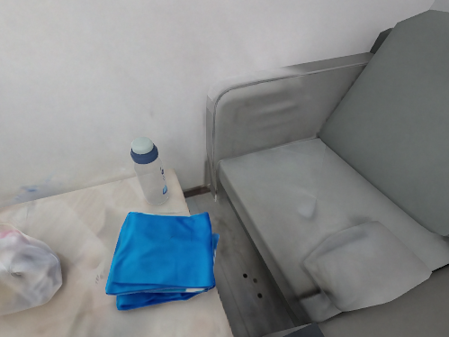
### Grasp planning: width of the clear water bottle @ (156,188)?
about 3.0 inches

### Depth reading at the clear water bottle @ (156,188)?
about 23.4 inches

